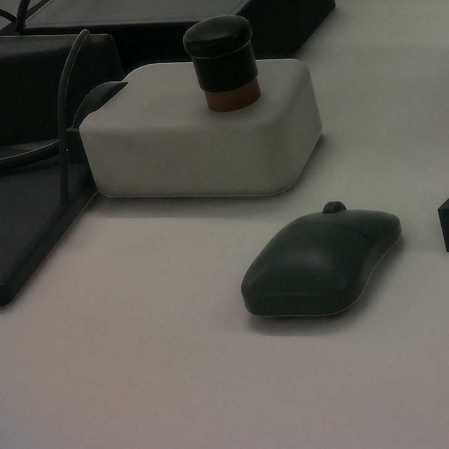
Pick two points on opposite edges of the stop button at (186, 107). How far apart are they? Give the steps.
Real size ≈ 13.2 cm
Edge pixels: (57, 114), (317, 101)
Size in pixels = sqrt((317 - 57)^2 + (114 - 101)^2) = 260 px
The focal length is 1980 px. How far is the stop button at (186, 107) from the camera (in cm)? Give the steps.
Depth = focal length * real size / size in pixels = 1980 * 13.2 / 260 = 100.5 cm
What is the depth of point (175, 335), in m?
0.878
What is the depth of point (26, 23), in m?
1.146
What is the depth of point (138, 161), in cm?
99.8
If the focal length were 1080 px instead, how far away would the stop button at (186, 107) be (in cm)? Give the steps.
Depth = focal length * real size / size in pixels = 1080 * 13.2 / 260 = 54.8 cm
